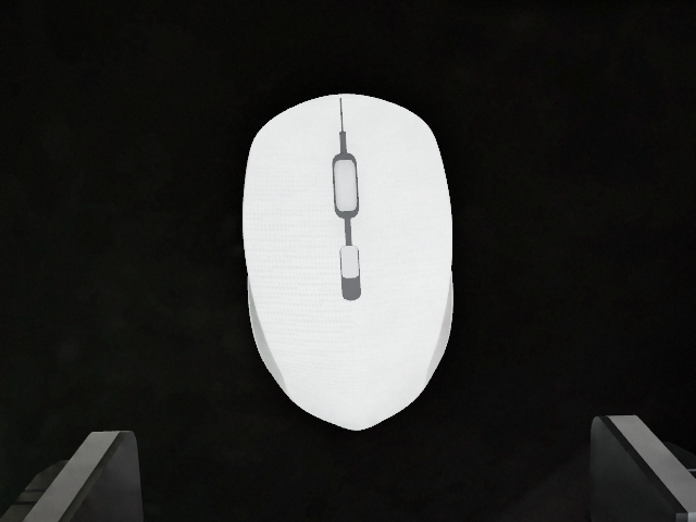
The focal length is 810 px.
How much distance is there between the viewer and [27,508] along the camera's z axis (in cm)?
12.2

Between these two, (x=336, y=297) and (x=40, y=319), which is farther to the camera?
(x=40, y=319)

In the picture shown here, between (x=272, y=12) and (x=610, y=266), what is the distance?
0.428 ft

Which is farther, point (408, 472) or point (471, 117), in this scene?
point (408, 472)

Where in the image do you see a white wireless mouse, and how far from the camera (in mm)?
(335, 299), 224 mm

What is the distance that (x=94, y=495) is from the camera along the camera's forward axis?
121 mm

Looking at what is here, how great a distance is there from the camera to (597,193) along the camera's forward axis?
25.0 centimetres

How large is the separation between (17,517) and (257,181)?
0.13m

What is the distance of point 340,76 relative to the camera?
24.0cm

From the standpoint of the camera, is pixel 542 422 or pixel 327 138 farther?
pixel 542 422

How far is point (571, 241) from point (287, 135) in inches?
3.75

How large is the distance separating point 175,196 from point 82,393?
0.07 meters

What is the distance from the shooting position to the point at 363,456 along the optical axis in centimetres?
27.1

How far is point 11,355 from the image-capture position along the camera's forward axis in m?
0.26

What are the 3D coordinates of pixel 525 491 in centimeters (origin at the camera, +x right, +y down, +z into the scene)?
(6.1, 7.8, 27.5)

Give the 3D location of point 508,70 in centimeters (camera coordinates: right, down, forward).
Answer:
(4.8, -5.7, 24.0)

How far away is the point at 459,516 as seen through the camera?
10.90 inches

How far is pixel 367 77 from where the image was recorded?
24.0 cm
